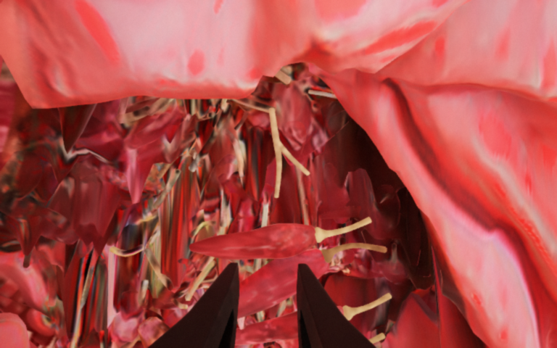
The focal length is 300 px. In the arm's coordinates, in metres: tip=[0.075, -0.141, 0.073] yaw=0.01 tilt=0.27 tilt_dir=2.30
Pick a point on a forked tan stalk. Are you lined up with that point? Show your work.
Forked tan stalk: at (276, 144)
Spot straight below the gripper: (300, 183)
Gap right in the image ~ -0.013 m
Gap up in the image ~ 0.033 m
Image right, in the arm's axes = (cos(yaw), sin(yaw)) = (cos(0.01), sin(0.01)) = (1.000, 0.010)
Image up, in the arm's axes = (-sin(yaw), cos(yaw)) = (-0.010, 1.000)
Move = gap right * image right + gap up * image up = -0.013 * (1.000, 0.010) + 0.033 * (-0.010, 1.000) = (-0.013, 0.033) m
Target = tip + move = (0.075, -0.141) + (-0.013, 0.033) = (0.062, -0.108) m
Length of the move = sqrt((-0.013)**2 + 0.033**2) = 0.035 m
Lined up (within 0.02 m)? 0.035 >= 0.02, so no
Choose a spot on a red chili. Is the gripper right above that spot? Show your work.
Red chili: at (246, 243)
Spot straight below the gripper: (300, 183)
Gap right in the image ~ -0.029 m
Gap up in the image ~ -0.030 m
Image right, in the arm's axes = (cos(yaw), sin(yaw)) = (cos(0.01), sin(0.01)) = (1.000, 0.010)
Image up, in the arm's axes = (-sin(yaw), cos(yaw)) = (-0.010, 1.000)
Move = gap right * image right + gap up * image up = -0.029 * (1.000, 0.010) + (-0.030) * (-0.010, 1.000) = (-0.029, -0.030) m
Target = tip + move = (0.075, -0.141) + (-0.029, -0.030) = (0.046, -0.171) m
Length of the move = sqrt((-0.029)**2 + (-0.030)**2) = 0.042 m
Lined up (within 0.02 m)? 0.042 >= 0.02, so no
